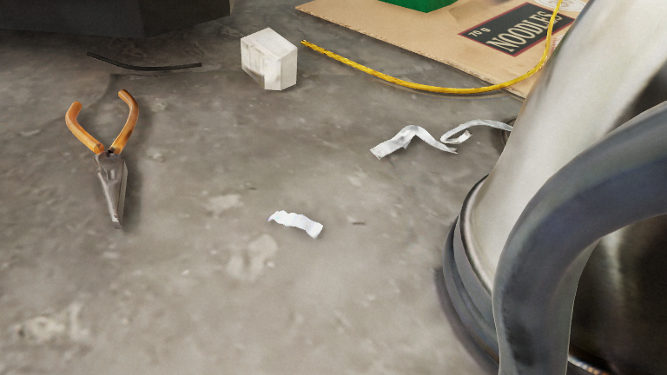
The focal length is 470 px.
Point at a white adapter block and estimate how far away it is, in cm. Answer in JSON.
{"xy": [271, 49], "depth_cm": 41.9}
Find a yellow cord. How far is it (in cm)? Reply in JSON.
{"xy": [425, 87], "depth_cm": 44.8}
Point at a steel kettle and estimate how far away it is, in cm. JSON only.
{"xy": [597, 185], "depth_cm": 10.1}
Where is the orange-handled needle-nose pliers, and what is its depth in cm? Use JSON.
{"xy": [108, 170], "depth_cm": 31.3}
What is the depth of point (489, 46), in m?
0.54
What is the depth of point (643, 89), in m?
0.16
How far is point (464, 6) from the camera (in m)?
0.63
